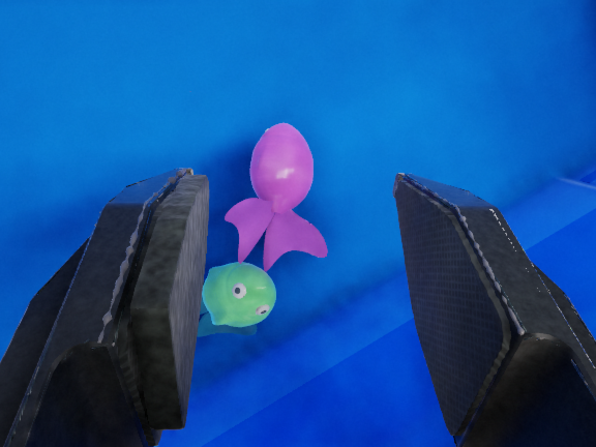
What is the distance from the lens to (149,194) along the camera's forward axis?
7.8 cm

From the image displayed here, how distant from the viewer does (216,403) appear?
0.487 ft

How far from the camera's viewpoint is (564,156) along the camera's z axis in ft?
0.56

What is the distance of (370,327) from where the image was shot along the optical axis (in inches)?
5.68

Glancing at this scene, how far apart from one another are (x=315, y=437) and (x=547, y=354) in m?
0.07

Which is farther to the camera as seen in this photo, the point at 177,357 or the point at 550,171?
the point at 550,171

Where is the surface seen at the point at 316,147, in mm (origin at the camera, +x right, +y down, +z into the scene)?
(6, -24, 150)

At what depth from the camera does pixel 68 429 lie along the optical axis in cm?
5.4

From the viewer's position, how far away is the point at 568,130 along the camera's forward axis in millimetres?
168

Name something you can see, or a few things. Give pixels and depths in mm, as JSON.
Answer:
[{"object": "pink toy fish", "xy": [277, 145], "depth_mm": 115}, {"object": "green toy fish", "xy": [250, 298], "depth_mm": 109}]

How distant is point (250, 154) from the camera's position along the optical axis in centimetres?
14.6

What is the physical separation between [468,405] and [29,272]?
127 millimetres

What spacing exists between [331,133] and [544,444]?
0.11 m

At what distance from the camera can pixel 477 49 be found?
153 mm

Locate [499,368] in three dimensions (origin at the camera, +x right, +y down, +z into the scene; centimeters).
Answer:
(2.6, 1.9, 6.2)

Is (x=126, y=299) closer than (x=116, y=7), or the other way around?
(x=126, y=299)

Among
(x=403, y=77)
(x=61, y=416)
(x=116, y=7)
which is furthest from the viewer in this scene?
(x=403, y=77)

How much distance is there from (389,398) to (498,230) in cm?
6.1
